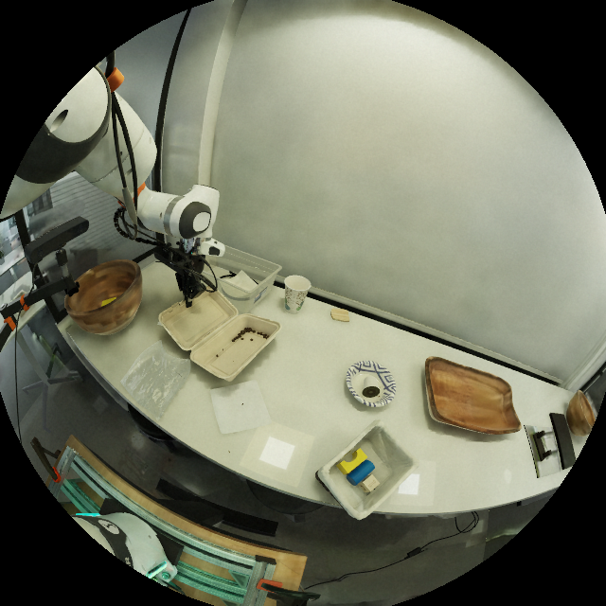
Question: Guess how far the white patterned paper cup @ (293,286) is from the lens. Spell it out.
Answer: seventy-six centimetres

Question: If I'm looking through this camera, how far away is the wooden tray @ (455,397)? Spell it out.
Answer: fifty-five centimetres

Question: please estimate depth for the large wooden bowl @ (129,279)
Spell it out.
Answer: sixty-one centimetres

